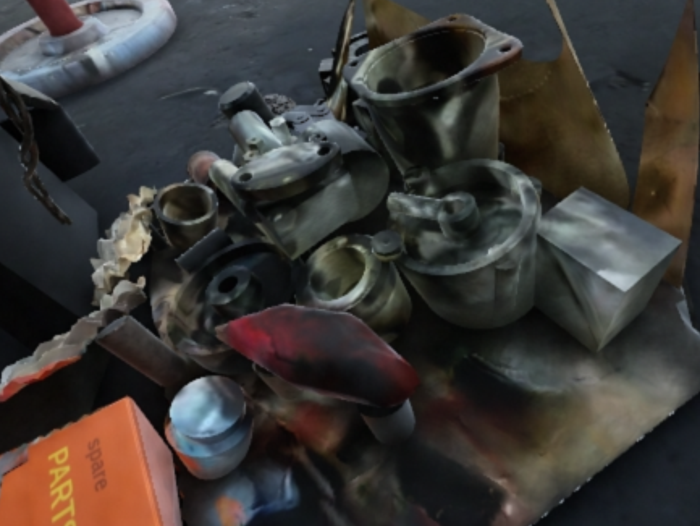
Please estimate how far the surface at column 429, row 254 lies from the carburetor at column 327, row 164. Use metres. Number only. 0.056
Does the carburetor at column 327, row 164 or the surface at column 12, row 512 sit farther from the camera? carburetor at column 327, row 164
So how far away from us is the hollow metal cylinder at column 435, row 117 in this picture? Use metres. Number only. 0.164
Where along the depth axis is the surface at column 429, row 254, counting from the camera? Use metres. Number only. 0.164
